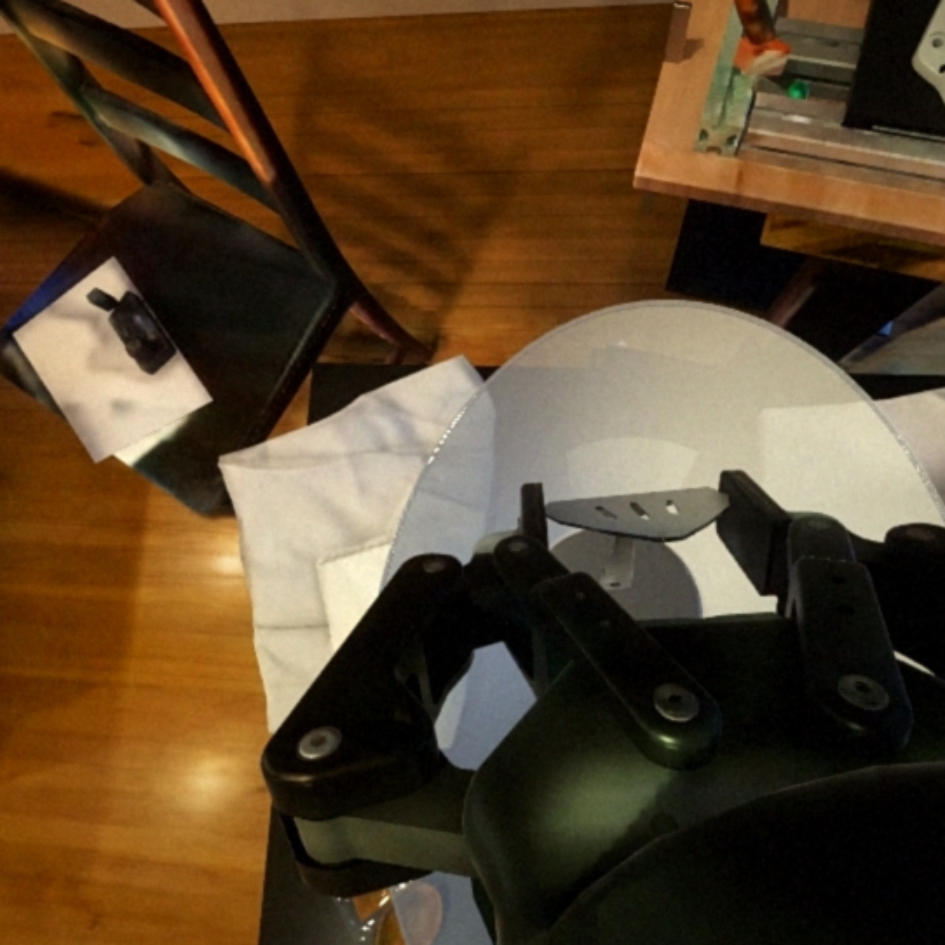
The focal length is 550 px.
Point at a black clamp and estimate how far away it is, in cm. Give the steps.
Position in the image: (128, 314)
Endpoints: (110, 294), (163, 365)
Apparent size = sqrt((163 - 110)^2 + (365 - 294)^2) = 89 px
True size: about 13.6 cm
Distance from the camera = focal length * true size / apparent size = 550 * 13.6 / 89 = 84.0 cm
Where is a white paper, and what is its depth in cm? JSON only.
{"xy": [96, 380], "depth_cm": 88.3}
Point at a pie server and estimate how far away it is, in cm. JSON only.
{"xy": [700, 518], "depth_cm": 11.7}
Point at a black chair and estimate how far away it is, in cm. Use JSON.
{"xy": [244, 278], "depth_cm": 87.7}
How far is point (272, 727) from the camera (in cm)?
45.9
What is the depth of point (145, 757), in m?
1.28
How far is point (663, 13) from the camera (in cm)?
133.8
